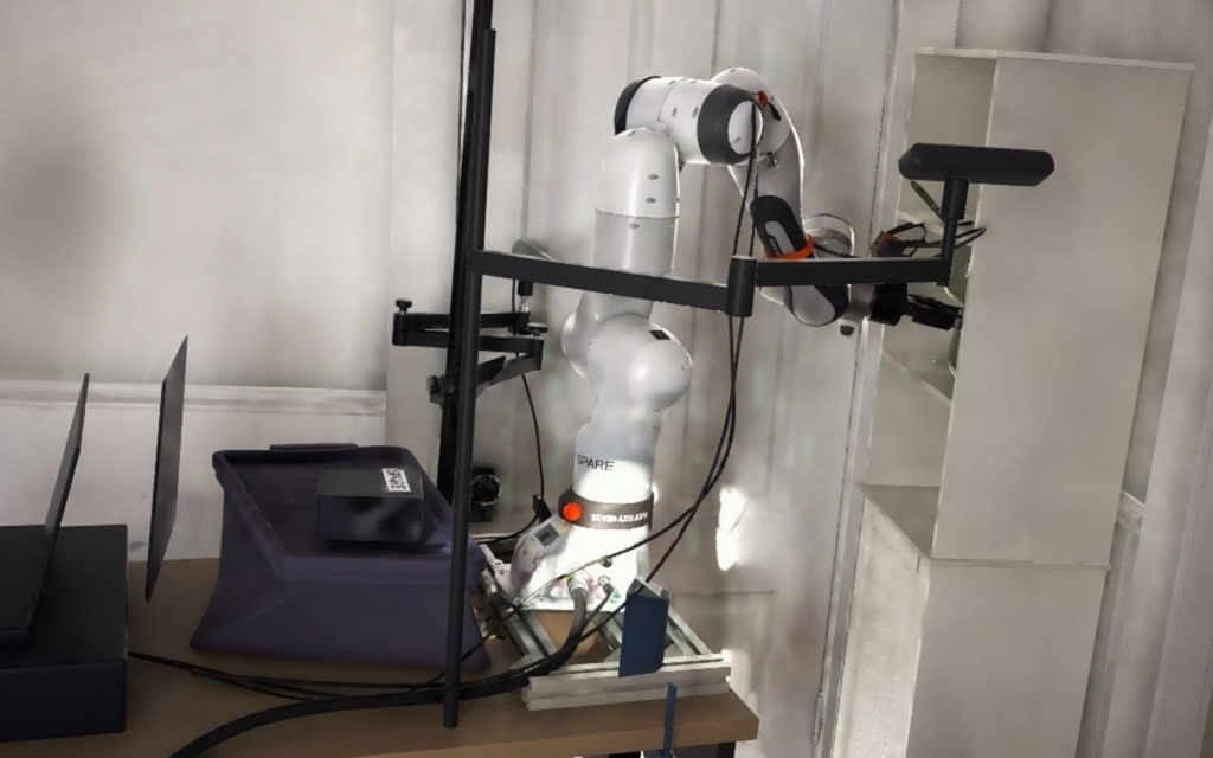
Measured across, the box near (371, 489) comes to 0.13 metres.
